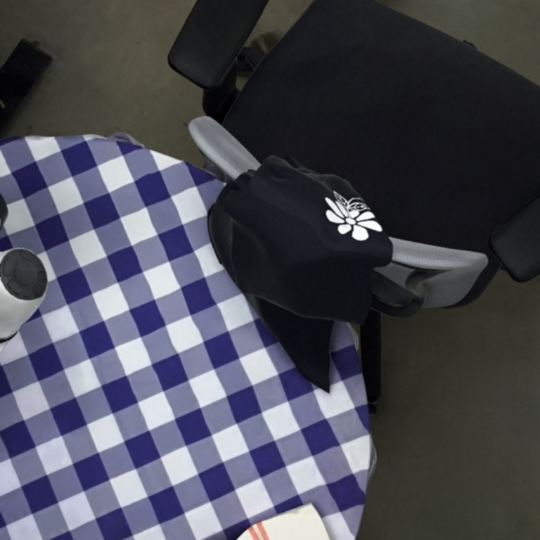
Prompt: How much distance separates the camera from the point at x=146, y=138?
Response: 3.55 m.

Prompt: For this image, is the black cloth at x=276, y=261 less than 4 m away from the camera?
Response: Yes.

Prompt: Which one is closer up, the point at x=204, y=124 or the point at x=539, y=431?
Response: The point at x=204, y=124.

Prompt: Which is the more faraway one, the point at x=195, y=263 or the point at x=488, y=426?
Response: The point at x=488, y=426.

